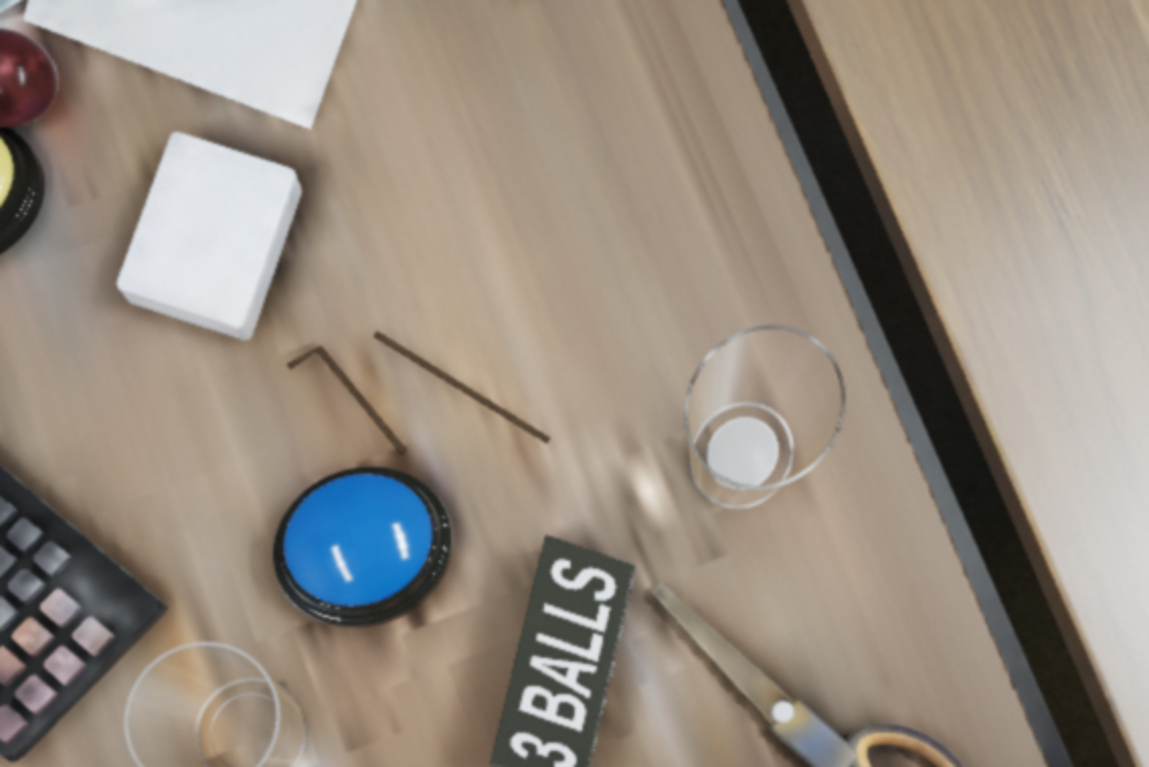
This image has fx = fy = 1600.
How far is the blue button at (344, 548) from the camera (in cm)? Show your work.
True size ≈ 9.4 cm
Edge pixels: (273, 548), (452, 548)
Size in pixels = 452 − 273 = 179 px
Distance = focal length × true size / size in pixels = 1600 × 9.4 / 179 = 84.0 cm
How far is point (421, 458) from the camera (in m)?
0.870
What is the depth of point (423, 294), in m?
0.887
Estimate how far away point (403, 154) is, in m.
0.900
